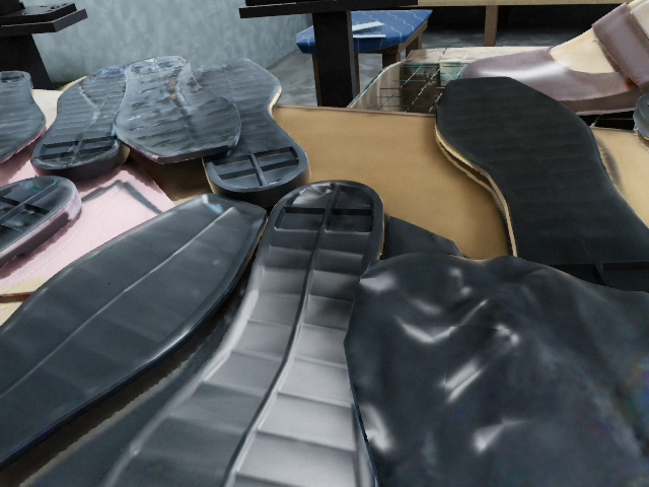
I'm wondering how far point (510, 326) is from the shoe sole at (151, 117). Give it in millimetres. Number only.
271
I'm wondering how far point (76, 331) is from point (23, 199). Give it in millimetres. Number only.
113
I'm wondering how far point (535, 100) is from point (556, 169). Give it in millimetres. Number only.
92
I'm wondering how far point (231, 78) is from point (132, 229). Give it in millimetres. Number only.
213
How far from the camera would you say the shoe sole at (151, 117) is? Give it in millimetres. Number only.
335
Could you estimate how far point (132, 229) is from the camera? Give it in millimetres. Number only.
241
